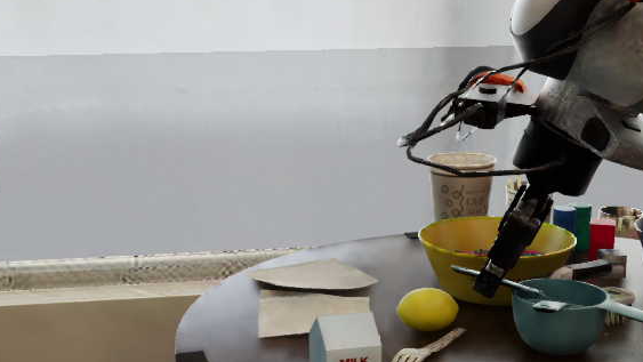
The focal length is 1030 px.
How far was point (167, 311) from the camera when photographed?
178.2cm

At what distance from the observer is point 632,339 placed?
1.040 meters

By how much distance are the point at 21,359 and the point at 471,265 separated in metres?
0.959

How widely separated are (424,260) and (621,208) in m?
0.782

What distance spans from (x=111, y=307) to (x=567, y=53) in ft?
3.855

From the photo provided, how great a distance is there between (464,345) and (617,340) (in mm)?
154

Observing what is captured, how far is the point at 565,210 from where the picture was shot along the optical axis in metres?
1.320

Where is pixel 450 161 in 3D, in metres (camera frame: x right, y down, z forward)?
(0.171, -0.026, 1.369)

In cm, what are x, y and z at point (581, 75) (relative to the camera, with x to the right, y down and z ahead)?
(20.5, -8.3, 82.0)

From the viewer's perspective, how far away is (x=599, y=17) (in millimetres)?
780

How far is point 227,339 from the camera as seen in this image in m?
1.040

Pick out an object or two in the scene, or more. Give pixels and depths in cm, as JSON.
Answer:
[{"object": "yellow lemon", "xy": [444, 307], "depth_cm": 104.4}, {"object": "large teal measuring cup", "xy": [554, 332], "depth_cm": 97.2}, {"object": "beige fork", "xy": [418, 353], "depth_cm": 96.5}]

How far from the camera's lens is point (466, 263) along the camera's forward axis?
1.110 metres

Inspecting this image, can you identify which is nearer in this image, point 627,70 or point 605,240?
point 627,70

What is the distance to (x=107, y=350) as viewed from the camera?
5.828ft

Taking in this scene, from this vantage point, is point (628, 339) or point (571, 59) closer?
point (571, 59)

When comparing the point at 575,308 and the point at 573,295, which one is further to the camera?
the point at 573,295

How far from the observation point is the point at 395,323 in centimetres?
108.5
